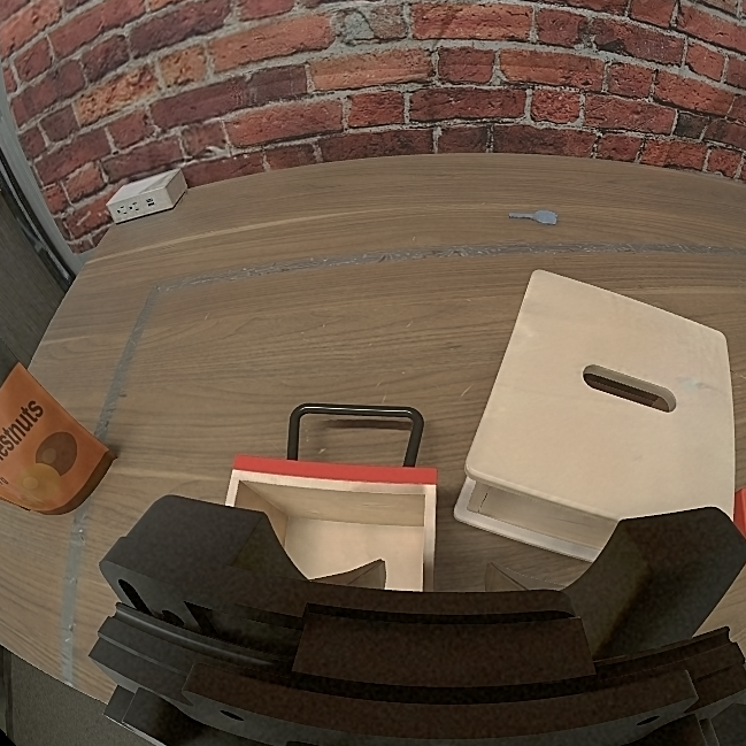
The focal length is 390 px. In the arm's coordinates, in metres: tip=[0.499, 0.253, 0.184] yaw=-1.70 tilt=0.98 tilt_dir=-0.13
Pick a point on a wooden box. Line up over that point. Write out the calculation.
Wooden box: pixel (566, 477)
Where the gripper would land: (434, 583)
Offset right in the image ≈ 0.060 m
Offset up in the image ≈ 0.042 m
Image right, in the arm's axes = (cos(yaw), sin(yaw)) = (cos(-1.70), sin(-1.70)) = (-0.129, -0.992)
Image up, in the arm's axes = (-sin(yaw), cos(yaw)) = (0.992, -0.129)
Move = offset right · image right + offset up · image up = 0.060 · (-0.129, -0.992) + 0.042 · (0.992, -0.129) = (0.034, -0.065) m
New position = tip + move = (0.499, 0.253) + (0.034, -0.065) = (0.533, 0.188) m
Distance to move = √(0.034² + (-0.065)²) = 0.073 m
Lined up to begin with (within 0.02 m)? 0.073 ≥ 0.02, so no
